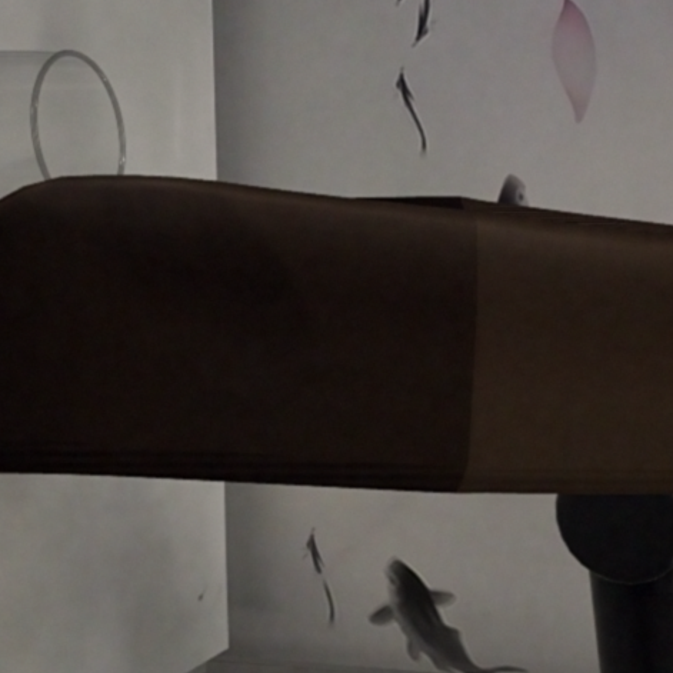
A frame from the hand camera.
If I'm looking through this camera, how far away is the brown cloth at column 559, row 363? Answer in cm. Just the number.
15.7
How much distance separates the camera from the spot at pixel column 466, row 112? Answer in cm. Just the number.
92.6
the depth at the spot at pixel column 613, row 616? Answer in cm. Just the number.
64.4
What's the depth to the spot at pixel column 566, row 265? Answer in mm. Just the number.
158
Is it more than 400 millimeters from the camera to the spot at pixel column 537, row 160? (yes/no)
Yes.
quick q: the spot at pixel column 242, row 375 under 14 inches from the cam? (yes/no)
Yes.
